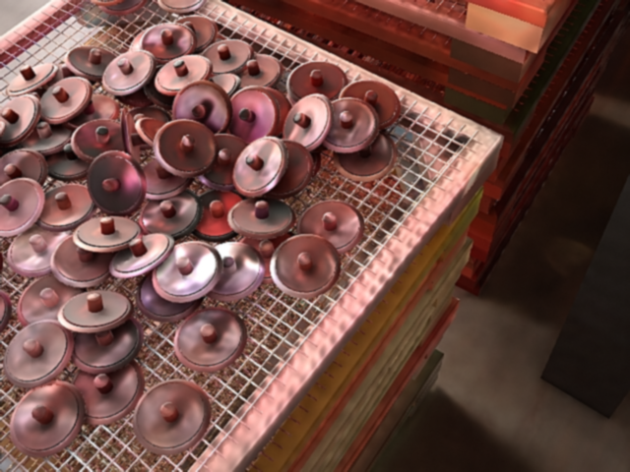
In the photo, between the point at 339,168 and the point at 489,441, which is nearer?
the point at 339,168

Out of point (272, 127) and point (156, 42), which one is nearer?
point (272, 127)

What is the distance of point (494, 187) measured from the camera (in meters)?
1.181

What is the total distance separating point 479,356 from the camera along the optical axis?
146.7cm

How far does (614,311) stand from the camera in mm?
1119

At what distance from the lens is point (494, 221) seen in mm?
1260

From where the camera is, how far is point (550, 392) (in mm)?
1415

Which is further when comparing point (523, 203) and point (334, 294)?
point (523, 203)

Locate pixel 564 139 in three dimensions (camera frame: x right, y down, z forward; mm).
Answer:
(547, -212, 1628)

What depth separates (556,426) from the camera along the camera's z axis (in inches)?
54.31

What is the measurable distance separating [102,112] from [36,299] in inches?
9.92

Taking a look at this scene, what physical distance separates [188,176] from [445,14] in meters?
0.404

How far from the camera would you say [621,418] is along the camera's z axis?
137.9 cm

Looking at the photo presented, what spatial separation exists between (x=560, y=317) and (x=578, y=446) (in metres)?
0.265

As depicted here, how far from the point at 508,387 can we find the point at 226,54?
876mm

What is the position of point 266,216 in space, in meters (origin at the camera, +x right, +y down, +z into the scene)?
(-0.050, -0.020, 0.764)

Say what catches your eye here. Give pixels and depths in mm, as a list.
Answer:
- pale pink mesh tray (443, 152): 838 mm
- shiny pinkish-red disc (272, 157): 778 mm

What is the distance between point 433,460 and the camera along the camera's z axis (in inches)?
53.58
